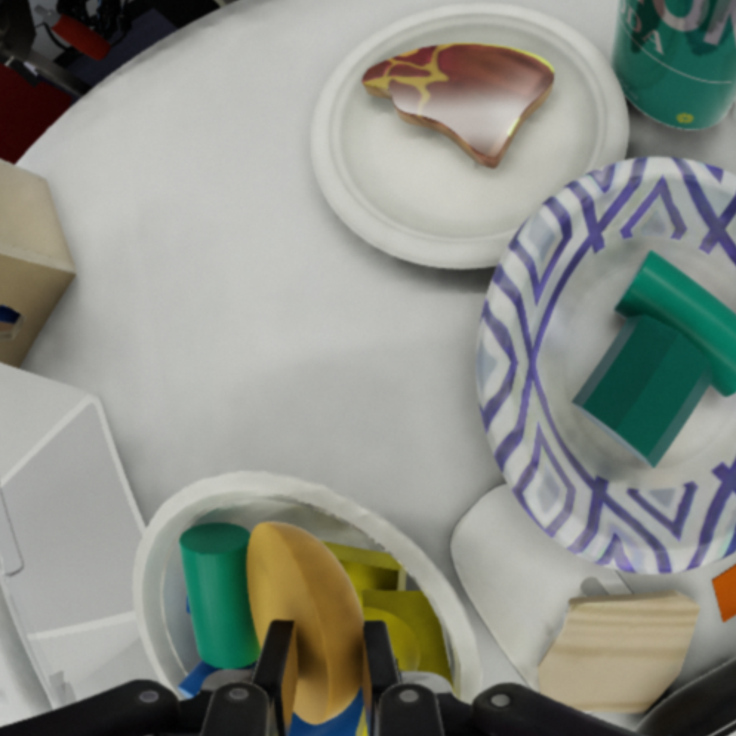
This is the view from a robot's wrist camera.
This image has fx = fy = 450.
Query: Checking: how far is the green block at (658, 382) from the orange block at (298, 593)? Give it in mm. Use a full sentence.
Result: The segment joining the green block at (658, 382) and the orange block at (298, 593) has a length of 127 mm.
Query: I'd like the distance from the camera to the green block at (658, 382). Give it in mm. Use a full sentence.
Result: The estimated depth of the green block at (658, 382) from the camera is 125 mm.
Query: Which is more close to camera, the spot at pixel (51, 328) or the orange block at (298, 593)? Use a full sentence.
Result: Comparing the spot at pixel (51, 328) with the orange block at (298, 593), the nearer to the camera is the orange block at (298, 593).
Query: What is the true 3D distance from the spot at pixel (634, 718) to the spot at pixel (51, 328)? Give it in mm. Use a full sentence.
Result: The spot at pixel (634, 718) and the spot at pixel (51, 328) are 455 mm apart.
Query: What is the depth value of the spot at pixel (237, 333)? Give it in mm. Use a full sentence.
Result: The camera sees the spot at pixel (237, 333) at a depth of 226 mm.
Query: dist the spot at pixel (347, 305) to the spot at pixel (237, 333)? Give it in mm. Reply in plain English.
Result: Straight-line distance, the spot at pixel (347, 305) to the spot at pixel (237, 333): 63 mm.
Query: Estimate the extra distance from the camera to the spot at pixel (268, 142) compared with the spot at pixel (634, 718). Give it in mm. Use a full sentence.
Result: The range offset of the spot at pixel (268, 142) beyond the spot at pixel (634, 718) is 82 mm.
